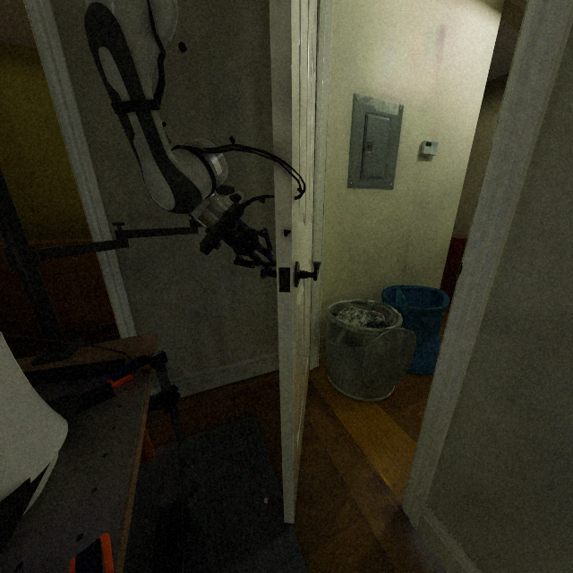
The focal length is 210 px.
Looking through the camera, the door located at x=295, y=270 is about 20 in away.
Looking through the camera, the spot at pixel x=218, y=45 is about 36 in away.
Looking through the camera, the spot at pixel x=540, y=247 is about 16 in away.
Looking through the camera, the hamper located at x=361, y=366 is about 49 in away.
Looking through the camera, the spot at pixel x=362, y=187 is about 54 in away.
